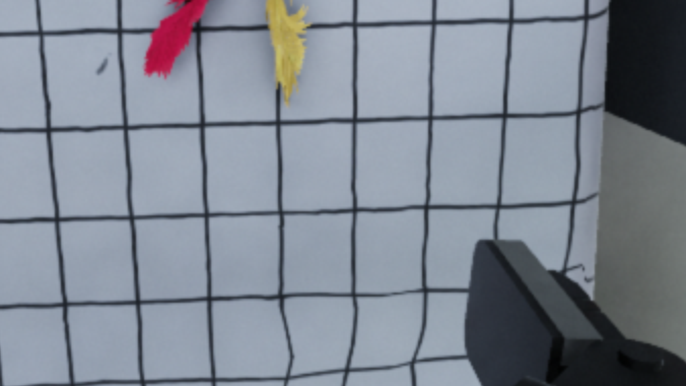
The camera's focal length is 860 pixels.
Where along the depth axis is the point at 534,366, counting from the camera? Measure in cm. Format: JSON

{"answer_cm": 12.1}

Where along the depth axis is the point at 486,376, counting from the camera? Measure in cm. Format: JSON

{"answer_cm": 14.2}

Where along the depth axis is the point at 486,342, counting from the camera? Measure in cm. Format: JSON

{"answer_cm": 14.2}

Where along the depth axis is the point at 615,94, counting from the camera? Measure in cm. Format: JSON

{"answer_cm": 61.8}

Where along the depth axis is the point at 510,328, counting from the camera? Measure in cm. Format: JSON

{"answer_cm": 13.1}

